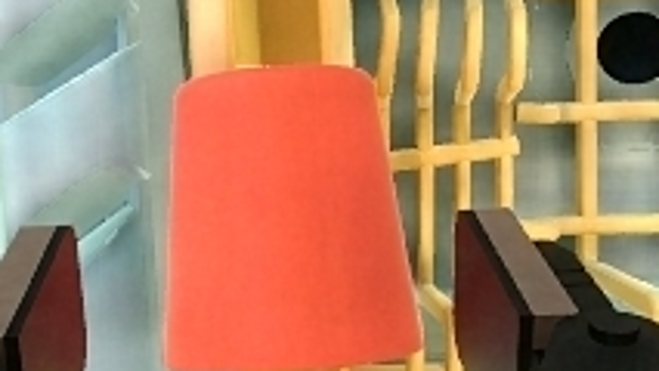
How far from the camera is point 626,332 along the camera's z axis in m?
0.11

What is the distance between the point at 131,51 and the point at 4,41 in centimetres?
2.4

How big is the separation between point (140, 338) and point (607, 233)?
0.11 meters

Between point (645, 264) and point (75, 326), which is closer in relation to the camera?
point (75, 326)

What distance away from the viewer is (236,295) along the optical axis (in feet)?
0.56

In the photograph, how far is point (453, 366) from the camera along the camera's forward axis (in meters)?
0.21

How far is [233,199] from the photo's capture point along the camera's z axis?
17.3 centimetres

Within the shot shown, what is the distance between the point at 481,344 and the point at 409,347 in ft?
0.12

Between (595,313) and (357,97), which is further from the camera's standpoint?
(357,97)

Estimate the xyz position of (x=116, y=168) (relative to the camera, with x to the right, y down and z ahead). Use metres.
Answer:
(-0.038, -0.003, 0.200)

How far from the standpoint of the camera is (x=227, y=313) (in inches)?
6.74

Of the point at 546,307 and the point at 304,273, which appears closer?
the point at 546,307

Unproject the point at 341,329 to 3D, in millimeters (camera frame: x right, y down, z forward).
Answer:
(2, 22, 170)

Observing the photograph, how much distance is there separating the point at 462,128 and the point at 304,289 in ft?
0.29

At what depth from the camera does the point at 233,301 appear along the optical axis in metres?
0.17

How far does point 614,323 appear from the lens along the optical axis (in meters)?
0.11

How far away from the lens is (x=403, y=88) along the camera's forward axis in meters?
0.27

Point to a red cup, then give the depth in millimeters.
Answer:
(279, 183), 172 millimeters
